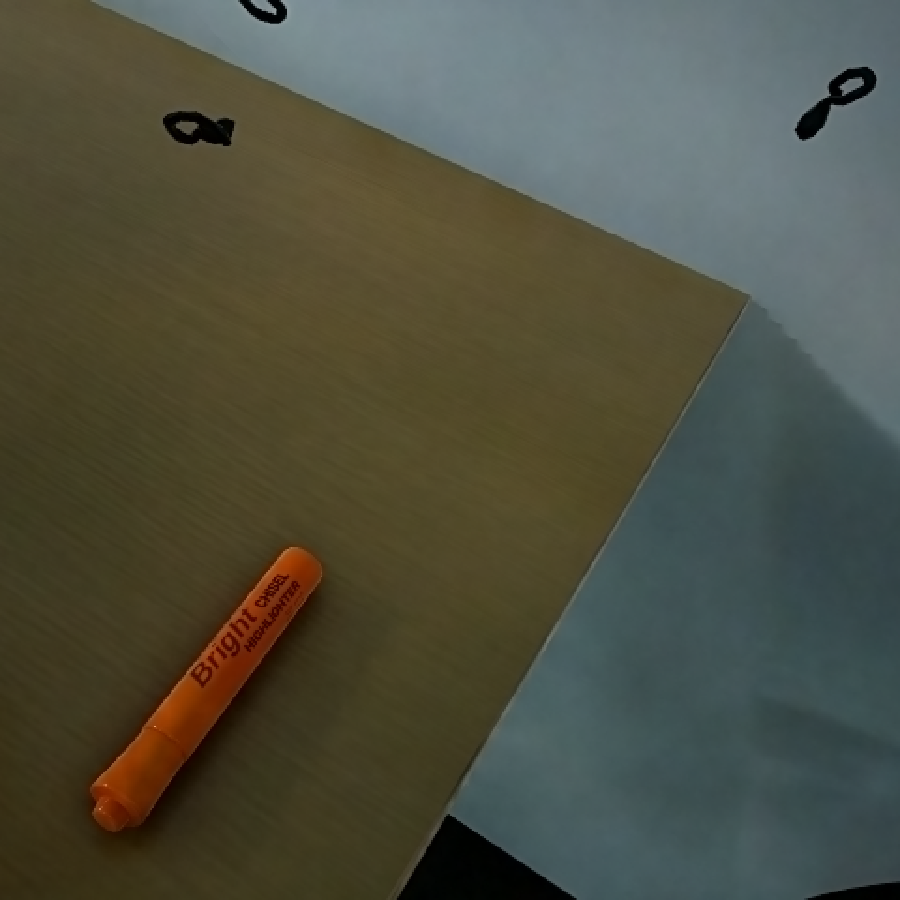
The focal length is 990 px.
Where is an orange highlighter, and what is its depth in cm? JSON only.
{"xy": [276, 600], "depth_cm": 36.1}
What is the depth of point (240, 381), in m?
0.473
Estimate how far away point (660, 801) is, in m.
0.922
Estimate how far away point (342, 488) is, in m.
0.433
